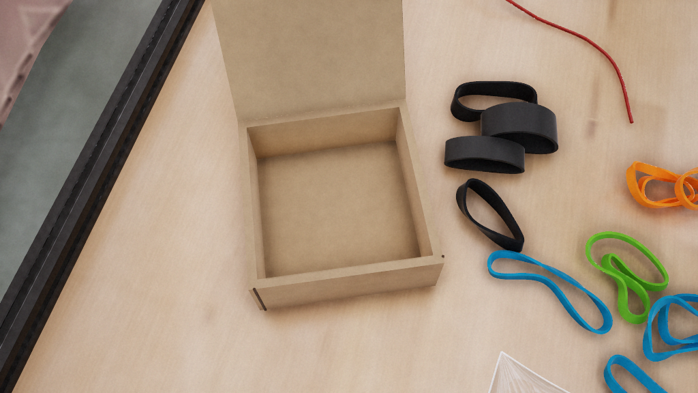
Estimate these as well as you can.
(1) How wide is the black rubber band at pixel <492, 160> where the fingers would close on it (inches)? No need to be exact.
Solution: 1 inch.
(2) Roughly how long would you say the black rubber band at pixel <492, 160> is (inches)? No need to be exact.
Solution: 2 inches.
(3) What's the distance to the green rubber band at pixel <611, 271> from the camera position (inches)? No need to be exact.
Solution: 14 inches.
